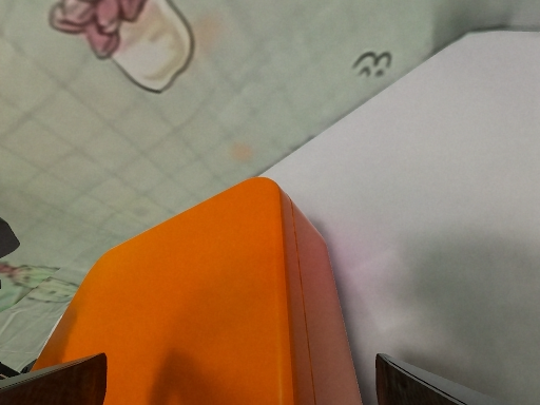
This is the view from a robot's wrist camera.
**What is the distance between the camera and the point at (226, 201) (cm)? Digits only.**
11.7

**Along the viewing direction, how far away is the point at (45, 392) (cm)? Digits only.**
4.4

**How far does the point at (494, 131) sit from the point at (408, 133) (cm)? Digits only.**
4.5

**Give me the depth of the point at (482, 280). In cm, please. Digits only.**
9.1

